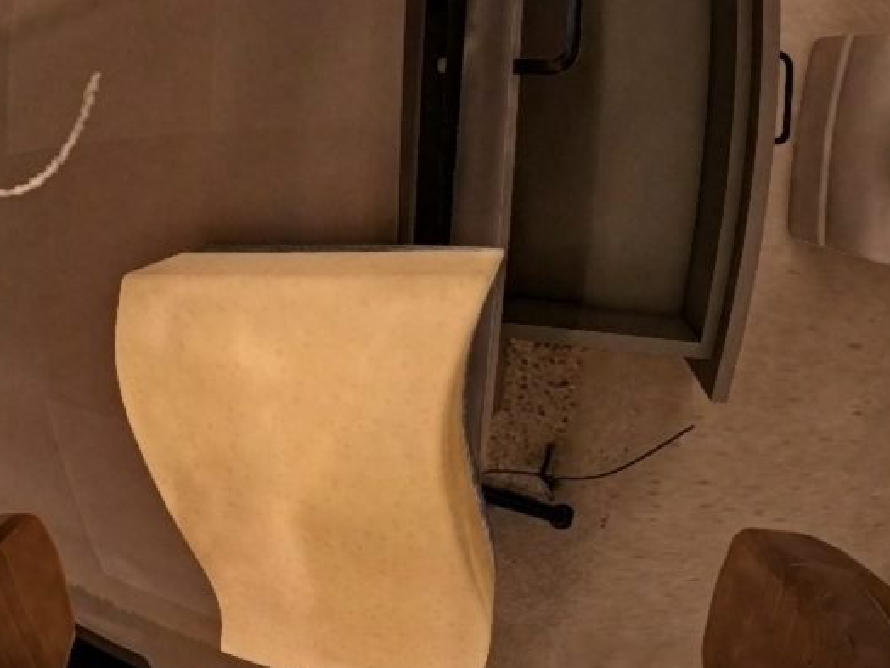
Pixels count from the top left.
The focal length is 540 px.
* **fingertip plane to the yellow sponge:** 25 mm
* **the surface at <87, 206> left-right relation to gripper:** left
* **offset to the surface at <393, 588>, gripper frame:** right: 1 mm, down: 16 mm, forward: 29 mm
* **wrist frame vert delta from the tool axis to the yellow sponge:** up: 8 mm
